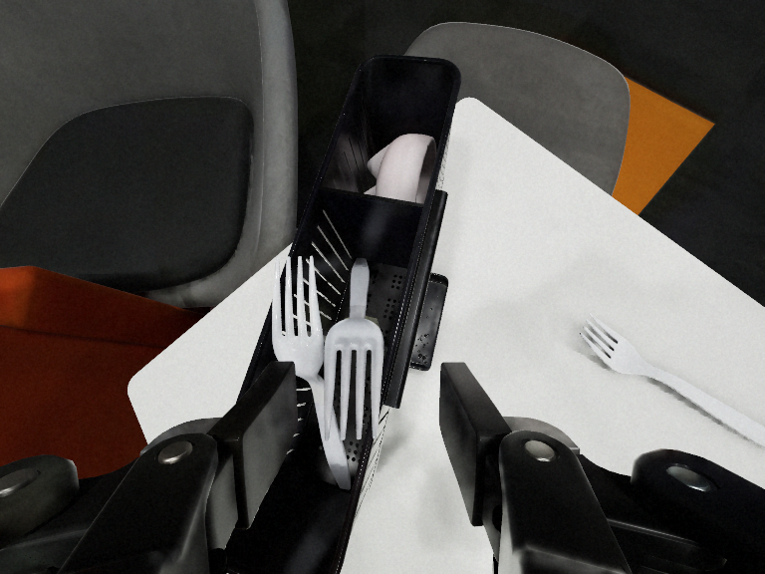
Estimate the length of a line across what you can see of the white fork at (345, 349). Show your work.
Actual size ~ 2.5 cm
Edges: (324, 349), (383, 349)
Size in pixels = 383 - 324 = 59 px
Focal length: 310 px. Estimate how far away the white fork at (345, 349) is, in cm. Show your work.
Depth = focal length * actual size / size in pixels = 310 * 2.5 / 59 = 13.1 cm
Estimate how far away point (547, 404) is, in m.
0.225
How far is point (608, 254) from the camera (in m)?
0.251
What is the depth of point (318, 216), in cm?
16.7
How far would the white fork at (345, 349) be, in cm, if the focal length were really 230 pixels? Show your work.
Depth = focal length * actual size / size in pixels = 230 * 2.5 / 59 = 9.7 cm
